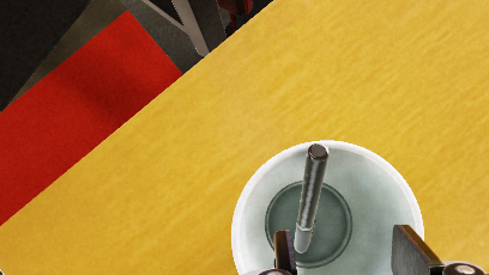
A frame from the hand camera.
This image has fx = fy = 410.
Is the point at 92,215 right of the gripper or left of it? left
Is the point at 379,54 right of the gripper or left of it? right
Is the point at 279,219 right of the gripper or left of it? left
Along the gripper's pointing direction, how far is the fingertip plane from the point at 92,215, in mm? 159
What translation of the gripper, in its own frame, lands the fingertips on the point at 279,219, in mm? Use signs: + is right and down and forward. (-18, 47, 148)
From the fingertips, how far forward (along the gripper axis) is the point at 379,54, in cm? 19.7
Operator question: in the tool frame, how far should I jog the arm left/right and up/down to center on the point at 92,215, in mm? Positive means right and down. (-169, 47)
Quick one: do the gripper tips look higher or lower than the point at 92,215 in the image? lower
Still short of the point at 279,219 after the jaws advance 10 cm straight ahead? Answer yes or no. yes
